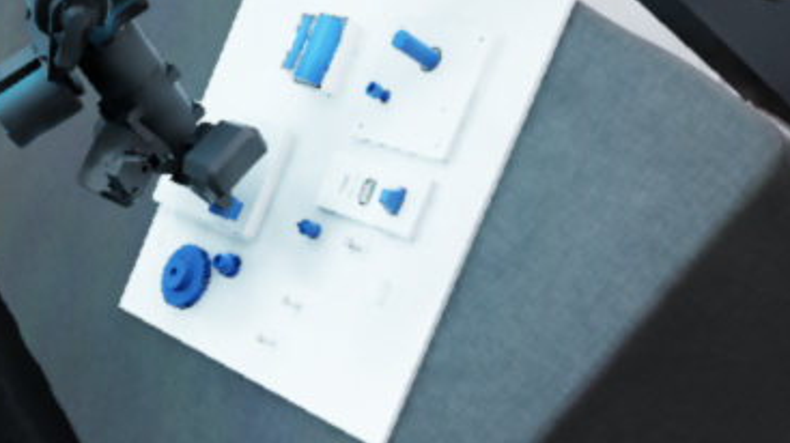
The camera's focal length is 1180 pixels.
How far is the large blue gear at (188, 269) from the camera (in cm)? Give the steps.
Actual span ~ 6.2 cm
Edge pixels: (176, 307), (197, 245)
Span in pixels = sqrt((197 - 176)**2 + (307 - 245)**2) = 65 px
Distance from the camera = focal length * actual span / span in pixels = 1180 * 6.2 / 65 = 112.6 cm
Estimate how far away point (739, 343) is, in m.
0.847
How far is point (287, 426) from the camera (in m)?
0.991
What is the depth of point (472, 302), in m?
0.888
